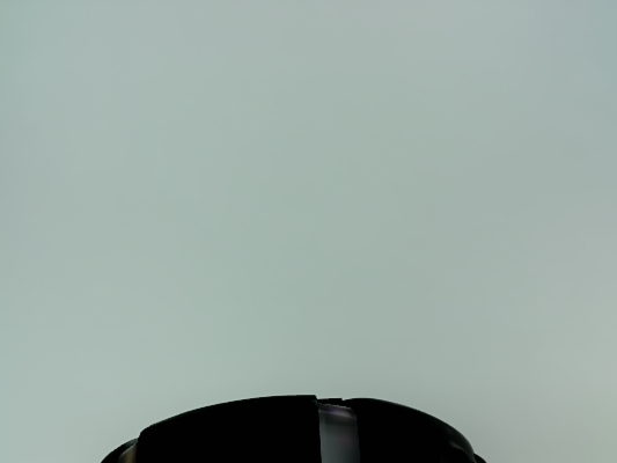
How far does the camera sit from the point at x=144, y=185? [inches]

11.3 in.

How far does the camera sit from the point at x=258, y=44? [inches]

12.8 in.

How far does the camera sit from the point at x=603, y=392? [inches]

9.6 in.

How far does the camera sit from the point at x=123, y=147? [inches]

11.7 in.

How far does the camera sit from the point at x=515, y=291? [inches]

10.3 in.

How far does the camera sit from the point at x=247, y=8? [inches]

13.3 in.

